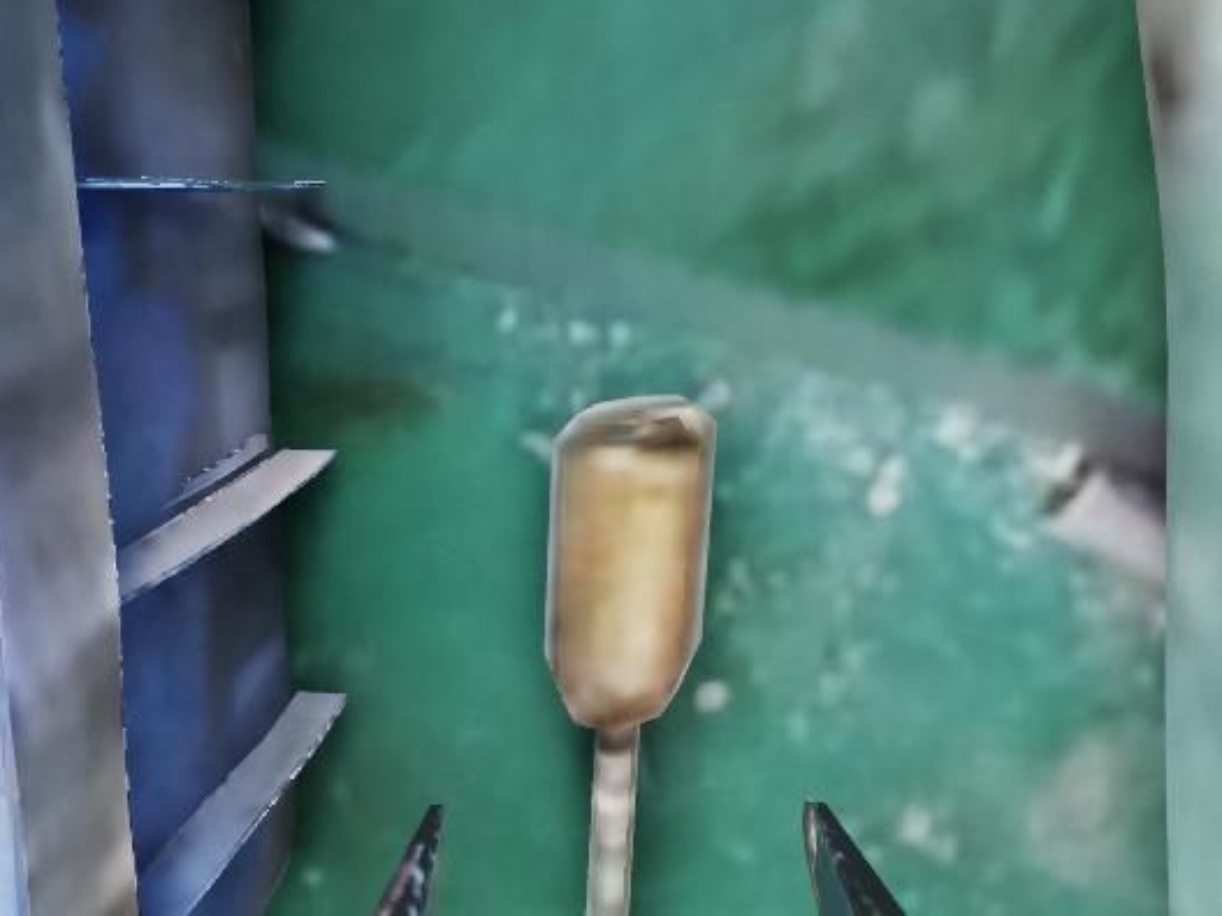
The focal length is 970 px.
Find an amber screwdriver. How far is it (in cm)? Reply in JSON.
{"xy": [620, 483], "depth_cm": 15.8}
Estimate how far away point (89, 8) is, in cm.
13.2
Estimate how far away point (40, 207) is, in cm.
10.2
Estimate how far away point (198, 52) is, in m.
0.16
